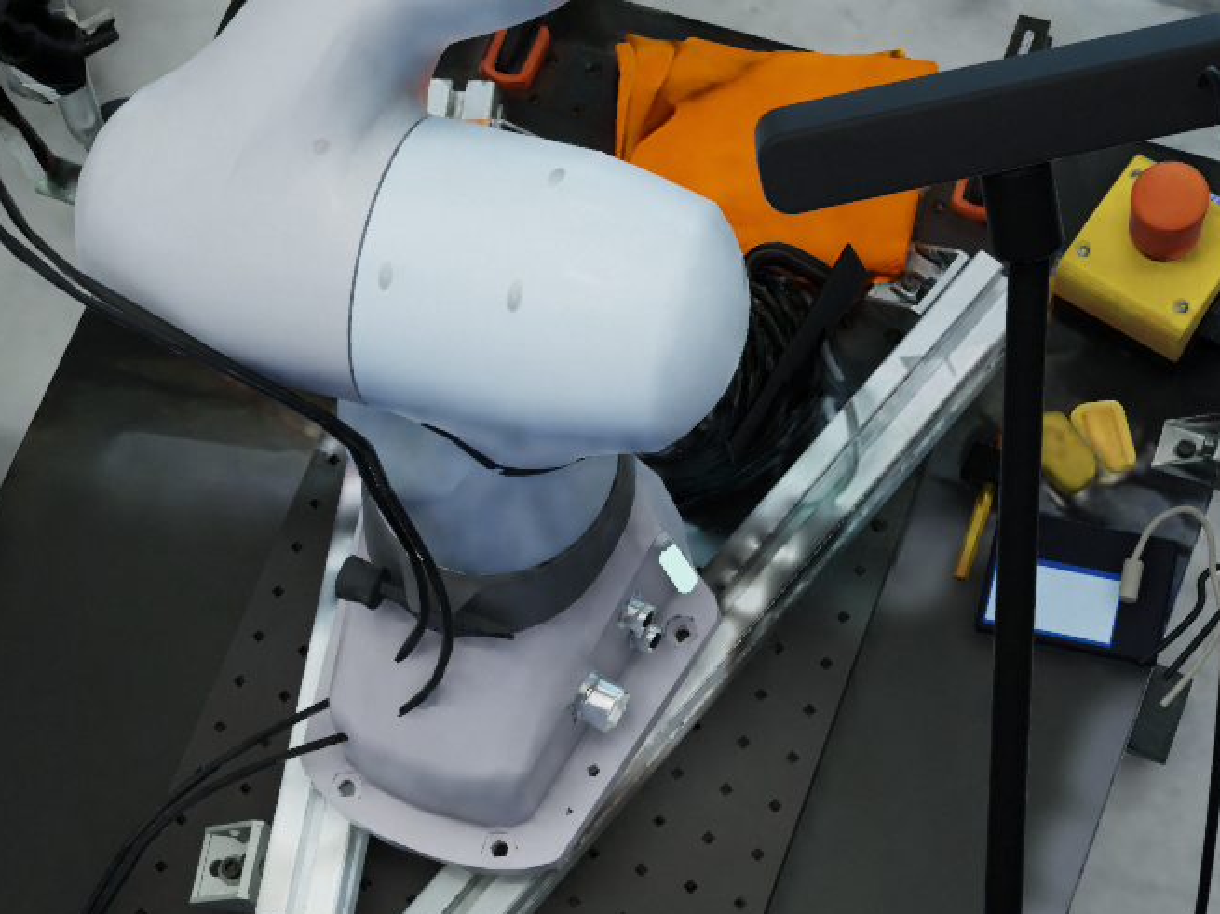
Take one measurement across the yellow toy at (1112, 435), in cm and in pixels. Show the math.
Real span ≈ 3.9 cm
Opposite edges: (1087, 403), (1134, 463)
Apparent span = √((1134 − 1087)² + (463 − 403)²) = 76 px
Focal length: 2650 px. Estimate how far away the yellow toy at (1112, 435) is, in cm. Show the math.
Depth = focal length × real span / apparent span = 2650 × 3.9 / 76 = 136.0 cm
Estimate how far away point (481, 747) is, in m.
1.186
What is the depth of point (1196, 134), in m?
2.167
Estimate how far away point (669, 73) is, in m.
1.414
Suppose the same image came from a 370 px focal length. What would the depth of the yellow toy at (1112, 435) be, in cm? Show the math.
Depth = focal length × real span / apparent span = 370 × 3.9 / 76 = 19.0 cm
